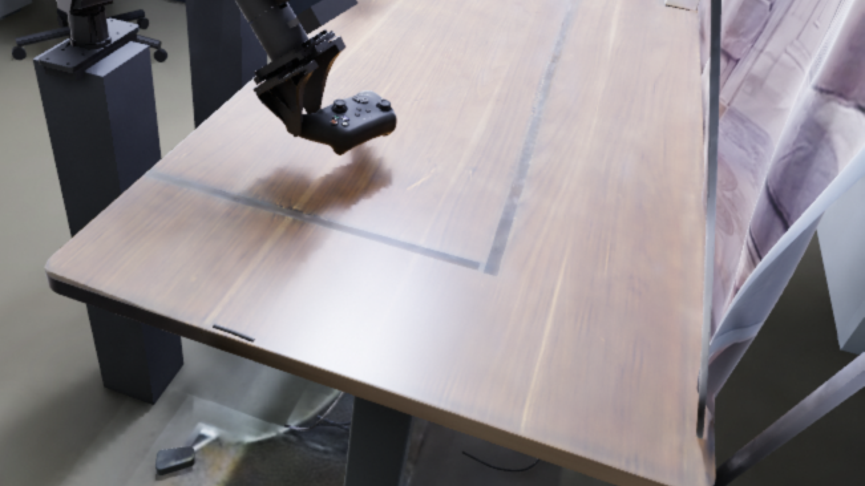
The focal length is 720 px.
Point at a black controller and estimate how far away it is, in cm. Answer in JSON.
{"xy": [358, 116], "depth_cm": 97.6}
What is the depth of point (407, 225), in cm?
94.1
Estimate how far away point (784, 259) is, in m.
0.648
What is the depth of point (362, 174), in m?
1.026
